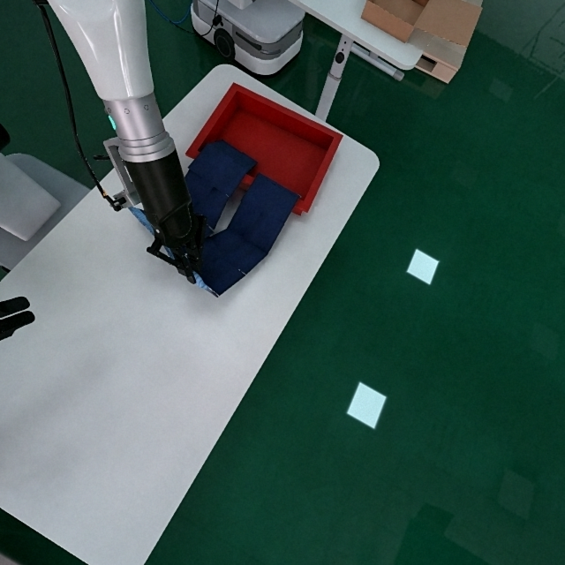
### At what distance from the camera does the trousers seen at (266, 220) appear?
around 0.74 metres

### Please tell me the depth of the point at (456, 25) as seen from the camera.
around 1.03 metres

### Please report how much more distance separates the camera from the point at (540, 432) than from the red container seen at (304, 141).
around 0.65 metres

